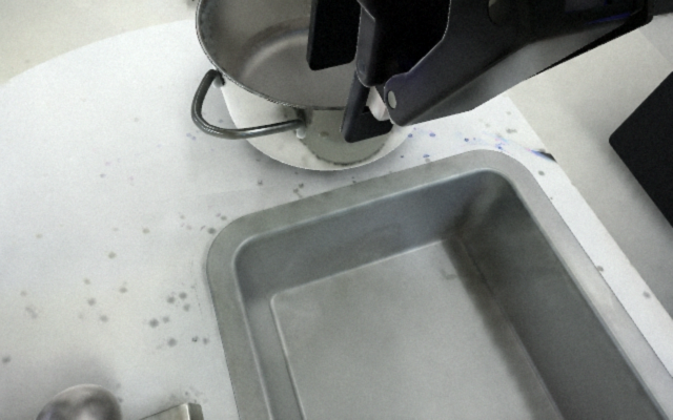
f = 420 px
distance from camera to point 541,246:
8.9 inches
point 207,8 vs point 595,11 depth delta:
5.6 inches
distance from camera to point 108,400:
5.4 inches
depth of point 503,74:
3.6 inches
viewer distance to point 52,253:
8.2 inches
